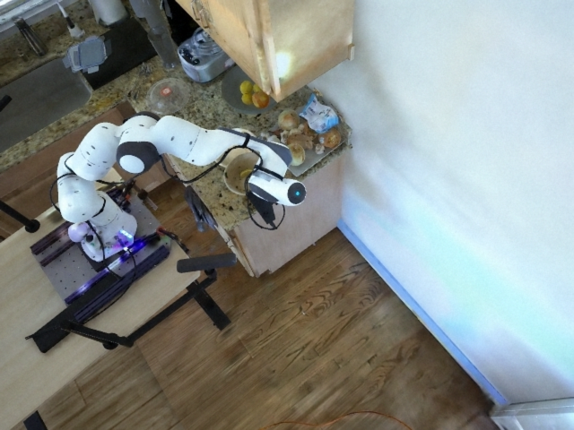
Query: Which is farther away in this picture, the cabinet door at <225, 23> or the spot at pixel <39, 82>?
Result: My answer is the spot at pixel <39, 82>.
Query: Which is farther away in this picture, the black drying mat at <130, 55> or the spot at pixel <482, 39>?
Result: My answer is the black drying mat at <130, 55>.
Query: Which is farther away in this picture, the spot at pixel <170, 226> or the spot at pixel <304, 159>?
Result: My answer is the spot at pixel <170, 226>.
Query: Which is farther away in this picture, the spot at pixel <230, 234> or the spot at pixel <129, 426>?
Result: My answer is the spot at pixel <129, 426>.
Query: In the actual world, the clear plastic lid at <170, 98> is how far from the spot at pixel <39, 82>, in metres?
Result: Roughly 0.86 meters in a straight line.
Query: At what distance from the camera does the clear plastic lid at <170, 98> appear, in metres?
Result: It's 2.03 meters away.
